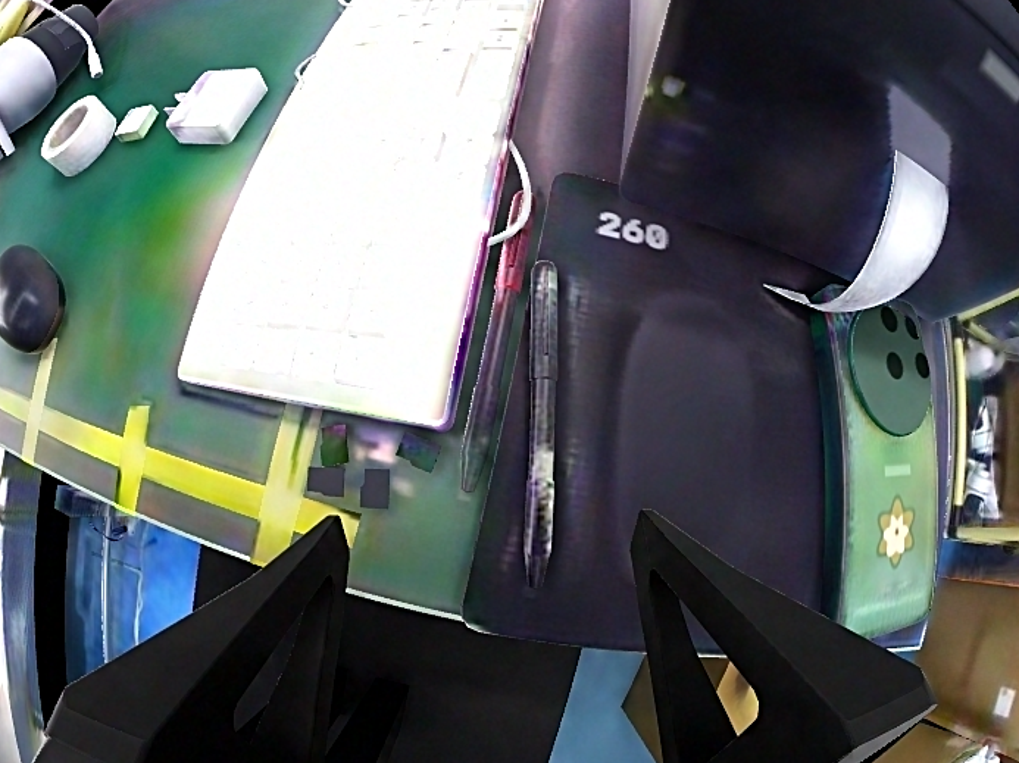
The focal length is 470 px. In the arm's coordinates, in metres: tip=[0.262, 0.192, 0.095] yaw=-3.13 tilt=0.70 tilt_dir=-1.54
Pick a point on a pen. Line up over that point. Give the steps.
Pen: pixel (540, 453)
Going straight down, the gripper lands at: (489, 519)
Gap right in the image ≈ 0.018 m
Gap up in the image ≈ 0.023 m
Image right, in the arm's axes = (cos(yaw), sin(yaw)) = (cos(-3.13), sin(-3.13)) = (-1.000, -0.012)
Image up, in the arm's axes = (-sin(yaw), cos(yaw)) = (0.012, -1.000)
Move = gap right × image right + gap up × image up = 0.018 × (-1.000, -0.012) + 0.023 × (0.012, -1.000) = (-0.018, -0.023) m
Goal = tip + move = (0.262, 0.192) + (-0.018, -0.023) = (0.244, 0.169) m
Distance to move = √((-0.018)² + (-0.023)²) = 0.029 m
Lined up before the move (within 0.02 m)? 0.029 ≥ 0.02, so no
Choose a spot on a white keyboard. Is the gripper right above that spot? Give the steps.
White keyboard: pixel (385, 234)
Going straight down, the gripper lands at: (489, 519)
Gap right in the image ≈ -0.038 m
Gap up in the image ≈ 0.107 m
Image right, in the arm's axes = (cos(yaw), sin(yaw)) = (cos(-3.13), sin(-3.13)) = (-1.000, -0.012)
Image up, in the arm's axes = (-sin(yaw), cos(yaw)) = (0.012, -1.000)
Move = gap right × image right + gap up × image up = -0.038 × (-1.000, -0.012) + 0.107 × (0.012, -1.000) = (0.039, -0.107) m
Goal = tip + move = (0.262, 0.192) + (0.039, -0.107) = (0.301, 0.085) m
Distance to move = √(0.039² + (-0.107)²) = 0.114 m
Lined up (within 0.02 m)? 0.114 ≥ 0.02, so no
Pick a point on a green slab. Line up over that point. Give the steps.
Green slab: pixel (857, 418)
Going straight down, the gripper lands at: (489, 519)
Gap right in the image ≈ 0.161 m
Gap up in the image ≈ 0.032 m
Image right, in the arm's axes = (cos(yaw), sin(yaw)) = (cos(-3.13), sin(-3.13)) = (-1.000, -0.012)
Image up, in the arm's axes = (-sin(yaw), cos(yaw)) = (0.012, -1.000)
Move = gap right × image right + gap up × image up = 0.161 × (-1.000, -0.012) + 0.032 × (0.012, -1.000) = (-0.161, -0.034) m
Goal = tip + move = (0.262, 0.192) + (-0.161, -0.034) = (0.101, 0.158) m
Distance to move = √((-0.161)² + (-0.034)²) = 0.165 m
Lined up before the move (within 0.02 m)? 0.165 ≥ 0.02, so no
